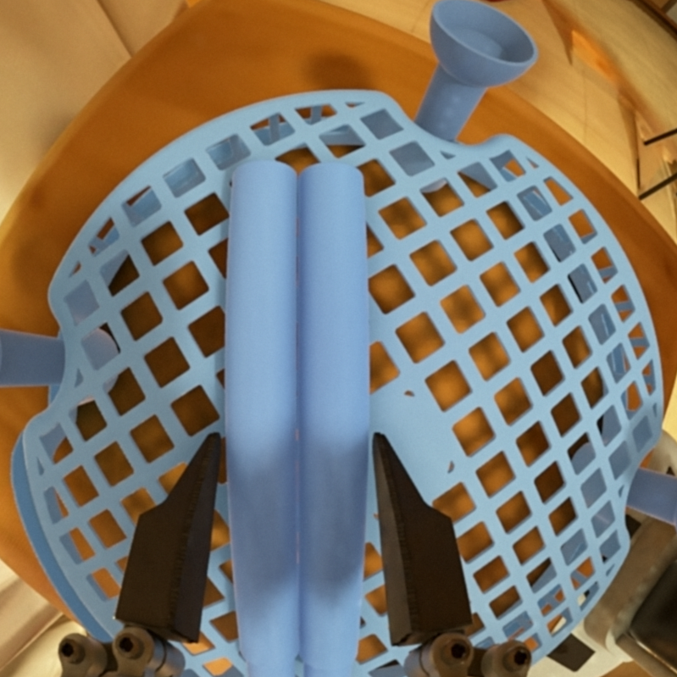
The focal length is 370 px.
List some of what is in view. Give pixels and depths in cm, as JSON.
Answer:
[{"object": "black stand", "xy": [656, 188], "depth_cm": 75.7}, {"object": "blue tube", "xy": [330, 564], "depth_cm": 9.3}]

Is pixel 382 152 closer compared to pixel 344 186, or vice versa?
pixel 344 186

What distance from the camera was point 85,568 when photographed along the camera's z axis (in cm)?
10.2

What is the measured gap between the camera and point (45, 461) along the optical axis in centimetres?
10.6

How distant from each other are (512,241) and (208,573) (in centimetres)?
16.8

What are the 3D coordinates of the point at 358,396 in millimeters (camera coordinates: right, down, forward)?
(6, 16, 101)

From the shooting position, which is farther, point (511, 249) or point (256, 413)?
point (511, 249)

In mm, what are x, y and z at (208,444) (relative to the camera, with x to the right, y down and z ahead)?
(-36, 29, 96)

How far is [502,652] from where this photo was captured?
1.90 inches

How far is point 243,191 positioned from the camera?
0.103m

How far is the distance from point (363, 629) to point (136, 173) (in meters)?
0.197

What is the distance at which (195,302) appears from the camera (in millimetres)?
118

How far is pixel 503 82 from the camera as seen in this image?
0.104m

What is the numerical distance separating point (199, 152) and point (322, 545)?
142 millimetres

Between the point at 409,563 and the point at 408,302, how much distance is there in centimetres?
8.3

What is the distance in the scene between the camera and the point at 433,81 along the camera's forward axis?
0.126m

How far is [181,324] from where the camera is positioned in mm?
117

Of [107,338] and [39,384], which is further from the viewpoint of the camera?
[107,338]
